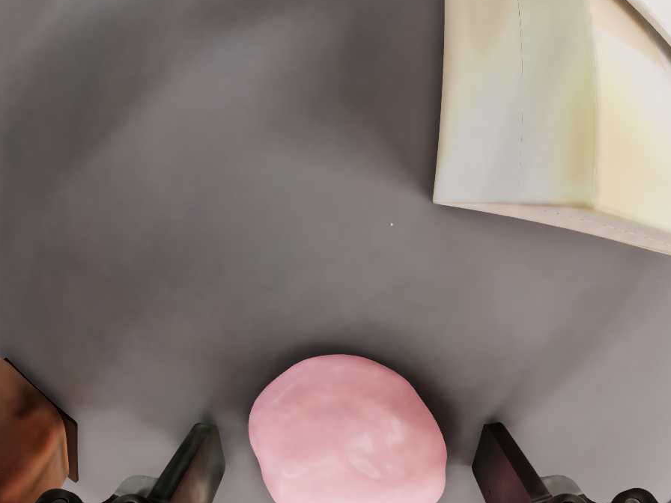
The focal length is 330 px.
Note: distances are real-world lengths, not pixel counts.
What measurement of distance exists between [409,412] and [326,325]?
0.032 m

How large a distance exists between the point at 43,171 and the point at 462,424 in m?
0.165

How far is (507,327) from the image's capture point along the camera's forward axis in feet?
0.276

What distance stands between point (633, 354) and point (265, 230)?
0.136 meters

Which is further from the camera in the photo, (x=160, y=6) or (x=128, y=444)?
(x=128, y=444)

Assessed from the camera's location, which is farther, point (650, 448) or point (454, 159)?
point (650, 448)

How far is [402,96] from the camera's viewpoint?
0.076 m

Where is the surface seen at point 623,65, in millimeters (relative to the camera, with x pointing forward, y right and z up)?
(19, 27, 18)

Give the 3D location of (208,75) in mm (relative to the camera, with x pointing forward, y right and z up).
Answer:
(77, -35, 48)

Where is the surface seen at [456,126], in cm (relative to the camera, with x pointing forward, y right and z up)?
(6.3, 2.5, 2.6)

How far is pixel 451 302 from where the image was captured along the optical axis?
84mm

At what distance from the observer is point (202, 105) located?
0.078m

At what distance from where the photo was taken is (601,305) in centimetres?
8.2

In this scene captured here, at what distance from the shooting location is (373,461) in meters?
0.076

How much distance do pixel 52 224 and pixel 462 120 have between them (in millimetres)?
126

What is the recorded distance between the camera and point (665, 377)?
0.085 m

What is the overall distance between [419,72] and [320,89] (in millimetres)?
26

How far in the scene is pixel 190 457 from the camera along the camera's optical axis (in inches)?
2.86

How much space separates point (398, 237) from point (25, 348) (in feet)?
0.511

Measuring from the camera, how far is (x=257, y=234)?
8.3 cm
